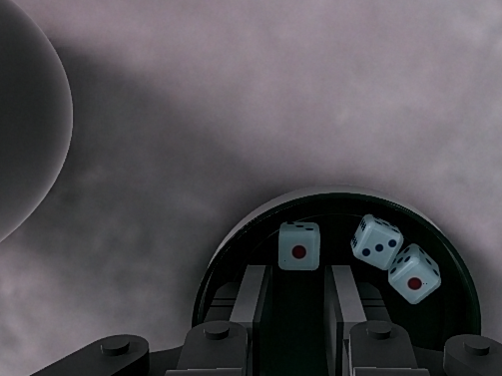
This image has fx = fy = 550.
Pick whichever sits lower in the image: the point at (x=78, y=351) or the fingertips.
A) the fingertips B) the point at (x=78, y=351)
B
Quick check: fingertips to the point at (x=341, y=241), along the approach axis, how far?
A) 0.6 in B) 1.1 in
A
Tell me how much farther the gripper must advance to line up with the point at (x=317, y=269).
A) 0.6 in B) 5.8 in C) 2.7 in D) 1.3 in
A
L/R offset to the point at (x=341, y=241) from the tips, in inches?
Right 0.5 in
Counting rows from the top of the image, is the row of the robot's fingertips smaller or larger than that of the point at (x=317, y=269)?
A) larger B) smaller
A
